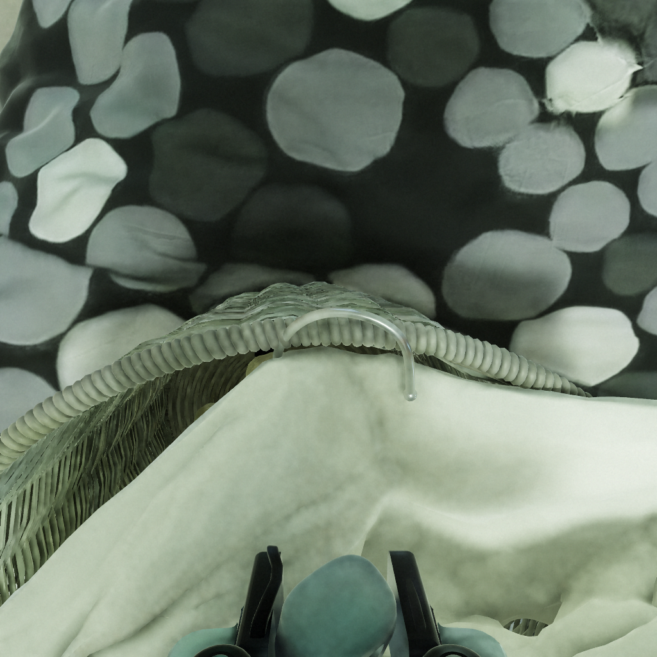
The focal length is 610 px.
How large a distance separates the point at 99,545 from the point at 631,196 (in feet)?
1.310

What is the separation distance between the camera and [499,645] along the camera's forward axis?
11.6 cm

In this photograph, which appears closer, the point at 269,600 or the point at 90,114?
the point at 269,600

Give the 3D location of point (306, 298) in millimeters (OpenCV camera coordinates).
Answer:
(-9, -12, 251)

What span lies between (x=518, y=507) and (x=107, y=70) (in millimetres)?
423

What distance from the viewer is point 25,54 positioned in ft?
1.691

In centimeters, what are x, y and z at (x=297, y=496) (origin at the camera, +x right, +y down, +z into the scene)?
(-0.8, 4.5, 16.5)

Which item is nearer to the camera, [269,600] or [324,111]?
[269,600]

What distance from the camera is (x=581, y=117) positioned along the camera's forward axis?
39.2 cm

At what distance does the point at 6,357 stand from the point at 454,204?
0.336m

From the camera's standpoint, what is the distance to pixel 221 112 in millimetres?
391

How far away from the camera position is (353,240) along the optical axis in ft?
1.374

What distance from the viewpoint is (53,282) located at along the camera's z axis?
419 mm

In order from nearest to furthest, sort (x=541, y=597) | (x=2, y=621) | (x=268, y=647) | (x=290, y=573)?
(x=268, y=647) → (x=2, y=621) → (x=290, y=573) → (x=541, y=597)

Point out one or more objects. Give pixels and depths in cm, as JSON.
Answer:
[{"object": "white hanger", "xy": [304, 319], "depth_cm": 16.4}]

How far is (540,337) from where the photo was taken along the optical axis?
1.490ft

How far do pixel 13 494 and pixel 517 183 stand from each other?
0.338 metres

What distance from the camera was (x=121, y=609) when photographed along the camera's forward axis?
13.8cm
